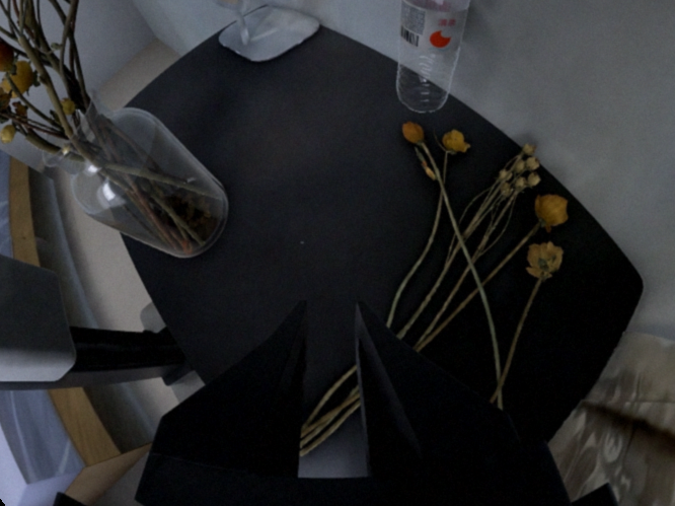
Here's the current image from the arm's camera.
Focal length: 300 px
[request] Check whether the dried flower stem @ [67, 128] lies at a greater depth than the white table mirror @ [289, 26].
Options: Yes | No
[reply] No
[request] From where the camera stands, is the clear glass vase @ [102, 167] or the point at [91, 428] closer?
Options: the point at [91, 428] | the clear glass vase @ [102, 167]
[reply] the clear glass vase @ [102, 167]
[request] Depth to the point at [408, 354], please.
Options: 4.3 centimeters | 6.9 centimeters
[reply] 6.9 centimeters
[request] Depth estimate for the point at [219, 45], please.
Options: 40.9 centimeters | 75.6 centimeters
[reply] 40.9 centimeters
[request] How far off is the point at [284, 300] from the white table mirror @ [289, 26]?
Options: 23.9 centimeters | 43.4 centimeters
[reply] 43.4 centimeters
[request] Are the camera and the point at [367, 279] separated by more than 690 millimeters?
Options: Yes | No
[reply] No
